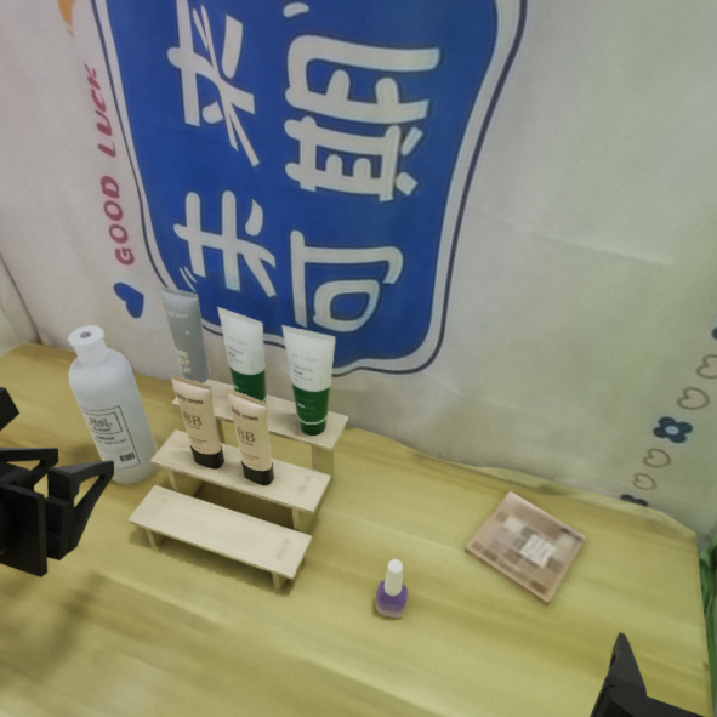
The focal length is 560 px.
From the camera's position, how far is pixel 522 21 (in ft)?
1.386

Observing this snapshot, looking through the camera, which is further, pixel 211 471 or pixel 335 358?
pixel 335 358

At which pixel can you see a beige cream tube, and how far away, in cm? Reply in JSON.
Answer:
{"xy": [200, 398], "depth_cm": 54.4}

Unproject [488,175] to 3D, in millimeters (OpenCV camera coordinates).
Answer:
(116, -163, 500)

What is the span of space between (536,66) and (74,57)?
18.02 inches

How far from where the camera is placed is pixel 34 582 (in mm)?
593

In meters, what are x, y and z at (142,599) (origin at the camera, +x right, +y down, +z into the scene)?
(-0.222, 0.249, 0.580)

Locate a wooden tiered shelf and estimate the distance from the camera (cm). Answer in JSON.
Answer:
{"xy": [268, 542], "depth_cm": 58.7}

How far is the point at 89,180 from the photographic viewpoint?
0.670 meters

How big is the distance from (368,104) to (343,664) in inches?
19.80

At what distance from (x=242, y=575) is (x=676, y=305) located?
506 millimetres

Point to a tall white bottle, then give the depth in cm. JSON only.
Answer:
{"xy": [100, 404], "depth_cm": 60.3}

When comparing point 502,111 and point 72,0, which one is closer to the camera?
point 502,111

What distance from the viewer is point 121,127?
589 mm

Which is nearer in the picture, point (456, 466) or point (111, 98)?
point (111, 98)

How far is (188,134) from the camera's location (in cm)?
57.2

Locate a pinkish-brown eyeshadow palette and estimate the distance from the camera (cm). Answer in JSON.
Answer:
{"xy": [525, 536], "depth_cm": 63.2}

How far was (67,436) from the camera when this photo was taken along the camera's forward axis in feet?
2.461

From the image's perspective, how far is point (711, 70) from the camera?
384mm

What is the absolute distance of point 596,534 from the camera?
0.646 m

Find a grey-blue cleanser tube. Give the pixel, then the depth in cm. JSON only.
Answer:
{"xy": [183, 305], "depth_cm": 56.0}

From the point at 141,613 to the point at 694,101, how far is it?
2.159ft
